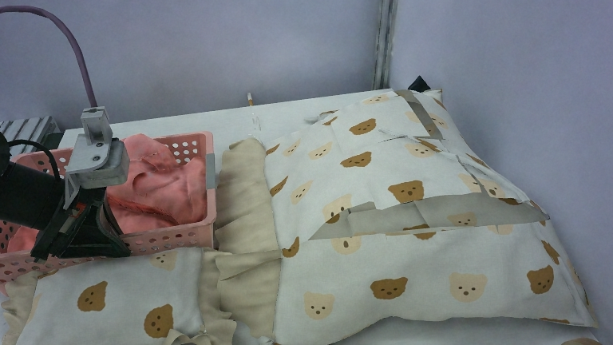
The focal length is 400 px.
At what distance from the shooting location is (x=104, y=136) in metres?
0.38

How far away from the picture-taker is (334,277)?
429mm

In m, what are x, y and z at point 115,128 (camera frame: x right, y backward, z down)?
(-0.387, -0.813, -0.088)

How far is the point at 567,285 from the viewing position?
44.4 cm

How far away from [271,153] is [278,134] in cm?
11.1

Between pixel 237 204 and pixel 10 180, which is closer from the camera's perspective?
pixel 10 180

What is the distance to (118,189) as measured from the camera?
0.52 metres

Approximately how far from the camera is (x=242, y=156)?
2.319 feet

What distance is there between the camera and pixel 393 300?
43.1 centimetres

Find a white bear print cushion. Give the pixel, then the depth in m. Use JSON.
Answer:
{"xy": [398, 253], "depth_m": 0.410}

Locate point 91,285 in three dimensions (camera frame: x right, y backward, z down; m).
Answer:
(-0.236, -0.440, 0.124)

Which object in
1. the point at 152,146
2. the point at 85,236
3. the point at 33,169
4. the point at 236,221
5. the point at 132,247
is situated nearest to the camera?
the point at 33,169

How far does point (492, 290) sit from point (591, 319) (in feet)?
0.45

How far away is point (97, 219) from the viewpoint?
417 mm

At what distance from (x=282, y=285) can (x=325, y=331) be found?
7.1cm

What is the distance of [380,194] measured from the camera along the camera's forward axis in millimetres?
438

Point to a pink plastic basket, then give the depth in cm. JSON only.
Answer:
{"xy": [207, 239], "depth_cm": 51.6}

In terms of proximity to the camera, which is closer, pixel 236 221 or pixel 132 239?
pixel 132 239

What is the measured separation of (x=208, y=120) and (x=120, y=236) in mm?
402
